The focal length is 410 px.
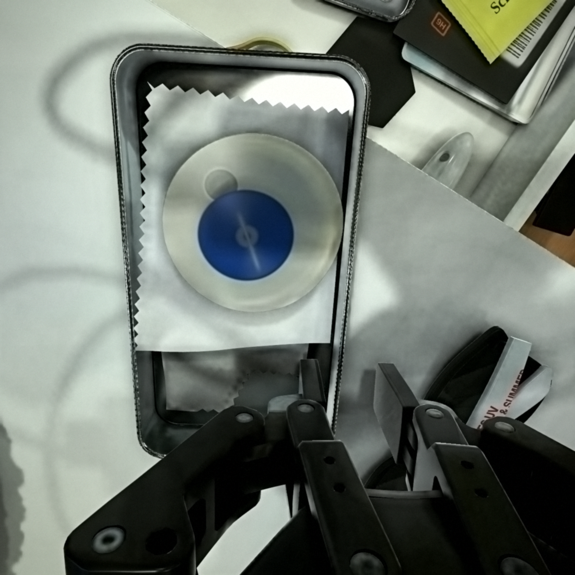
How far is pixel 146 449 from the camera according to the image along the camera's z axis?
165 millimetres

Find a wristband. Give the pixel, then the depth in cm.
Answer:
(261, 40), 25.3 cm

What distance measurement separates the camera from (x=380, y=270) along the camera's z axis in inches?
6.69

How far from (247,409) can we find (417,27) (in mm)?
263

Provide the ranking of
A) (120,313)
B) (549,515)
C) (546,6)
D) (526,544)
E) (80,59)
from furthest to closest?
(546,6)
(120,313)
(80,59)
(549,515)
(526,544)

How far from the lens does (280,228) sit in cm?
12.6

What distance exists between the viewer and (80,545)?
73mm

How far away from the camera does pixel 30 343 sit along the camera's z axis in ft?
0.583

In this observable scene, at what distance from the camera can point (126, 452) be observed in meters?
0.197

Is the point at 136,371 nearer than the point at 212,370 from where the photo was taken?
Yes

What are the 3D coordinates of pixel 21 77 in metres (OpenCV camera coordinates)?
(-0.095, -0.075, 0.144)

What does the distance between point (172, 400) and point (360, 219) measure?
0.372 feet

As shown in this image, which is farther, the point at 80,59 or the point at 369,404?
the point at 369,404

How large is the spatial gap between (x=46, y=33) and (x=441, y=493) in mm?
187

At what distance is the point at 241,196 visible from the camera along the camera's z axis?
0.122 m

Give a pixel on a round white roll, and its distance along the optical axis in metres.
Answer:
[232,191], 0.122 metres

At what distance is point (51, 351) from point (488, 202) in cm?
27.4

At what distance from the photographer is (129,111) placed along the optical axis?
0.449 ft

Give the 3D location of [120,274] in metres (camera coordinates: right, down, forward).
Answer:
(-0.070, -0.005, 0.168)
